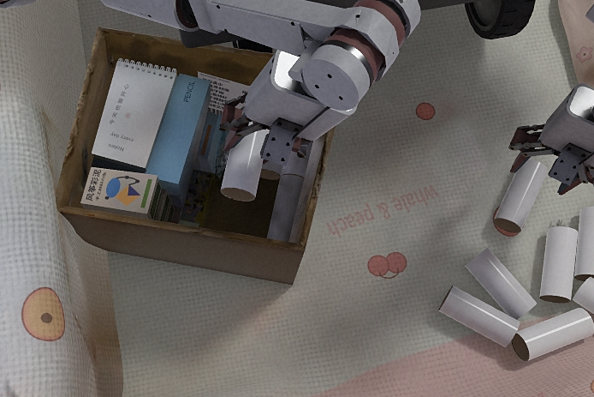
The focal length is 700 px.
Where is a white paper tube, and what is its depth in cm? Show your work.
Position in the image: (485, 323)
Edges: (445, 297), (514, 335)
Apparent size = √((514 - 445)² + (335 - 297)²) = 79 px
Physical size ≈ 10.3 cm
Depth = focal length × physical size / apparent size = 700 × 10.3 / 79 = 91.3 cm
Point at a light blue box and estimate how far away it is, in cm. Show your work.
Position in the image: (166, 151)
Edges: (161, 127), (198, 139)
Apparent size = √((198 - 161)² + (139 - 127)²) = 39 px
Physical size ≈ 5.4 cm
Depth = focal length × physical size / apparent size = 700 × 5.4 / 39 = 96.9 cm
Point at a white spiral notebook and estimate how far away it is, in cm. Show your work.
Position in the image: (123, 107)
Edges: (120, 164), (149, 63)
Apparent size = √((149 - 120)² + (164 - 63)²) = 105 px
Physical size ≈ 14.1 cm
Depth = focal length × physical size / apparent size = 700 × 14.1 / 105 = 94.0 cm
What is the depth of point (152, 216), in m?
0.88
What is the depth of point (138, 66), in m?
0.91
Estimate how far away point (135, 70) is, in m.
0.91
